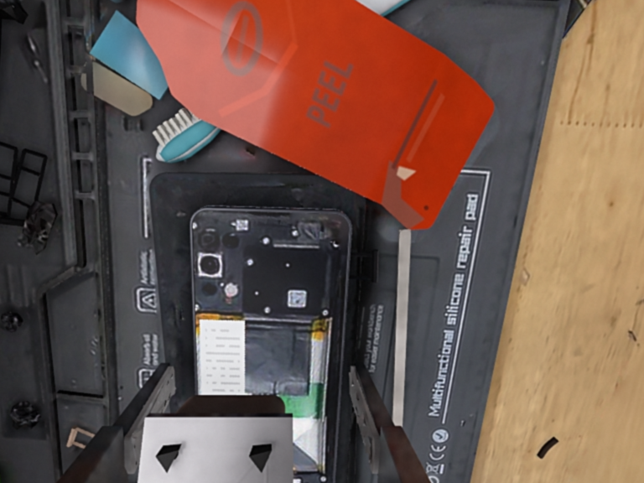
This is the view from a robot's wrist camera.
- If I'm looking through this camera, how far away is the red plastic film at x=267, y=12? [cm] Leave out the unit.
= 11.5
- distance from camera to the spot at x=27, y=107? [cm] Leave out the unit.
= 12.0
- I'd like the distance from the camera to the spot at x=579, y=149. [cm] Leave out the unit.
= 16.5
- Measure the straight-line distance from the red plastic film at x=267, y=12 to the spot at x=368, y=117. [cm] Leave out the unit.
= 6.3
- What is the depth value of the spot at x=368, y=117? [cm] Leave out the unit.
= 13.0
- Which is closer: the spot at x=355, y=252, the spot at x=515, y=355?
= spot at x=355, y=252
- Is the spot at x=262, y=381 more than 30 centimetres from where the picture was taken? Write 1 for yes and 0 for no.
= 0
